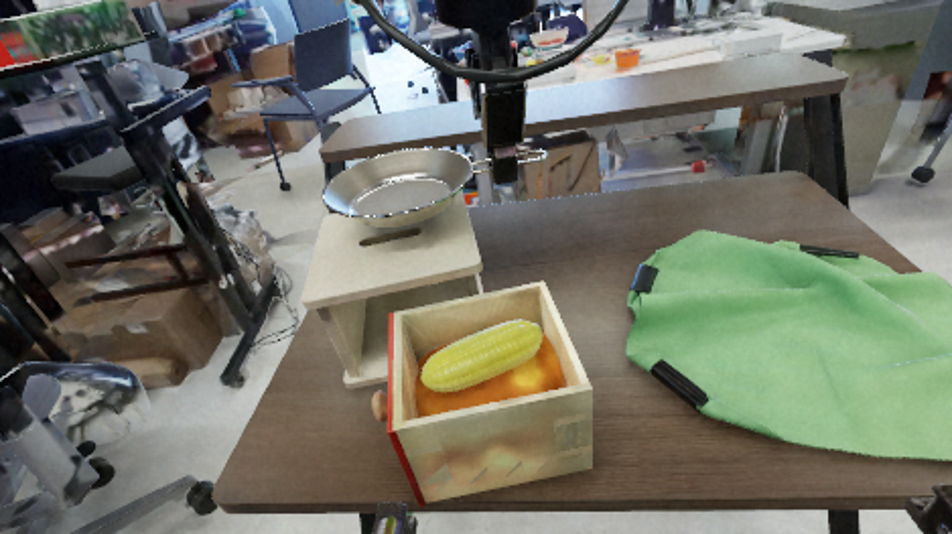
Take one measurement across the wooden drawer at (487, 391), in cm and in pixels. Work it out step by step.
Physical size ≈ 15.6 cm
Edge pixels: (375, 416), (584, 370)
Size in pixels = √((584 − 375)² + (416 − 370)²) = 214 px
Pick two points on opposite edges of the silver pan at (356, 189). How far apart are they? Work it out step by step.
Physical size ≈ 15.2 cm
Edge pixels: (322, 203), (493, 169)
Size in pixels = √((493 − 322)² + (203 − 169)²) = 174 px
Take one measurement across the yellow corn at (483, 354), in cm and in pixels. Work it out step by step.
Physical size ≈ 9.2 cm
Edge pixels: (422, 379), (541, 332)
Size in pixels = √((541 − 422)² + (379 − 332)²) = 128 px
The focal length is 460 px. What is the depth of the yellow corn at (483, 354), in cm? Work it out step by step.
Depth = focal length × physical size ÷ size in pixels = 460 × 9.2 ÷ 128 = 33.1 cm
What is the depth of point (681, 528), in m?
0.936
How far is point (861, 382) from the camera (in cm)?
34.4
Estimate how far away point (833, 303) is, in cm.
40.6
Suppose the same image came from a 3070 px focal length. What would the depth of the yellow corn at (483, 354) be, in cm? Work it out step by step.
Depth = focal length × physical size ÷ size in pixels = 3070 × 9.2 ÷ 128 = 220.7 cm
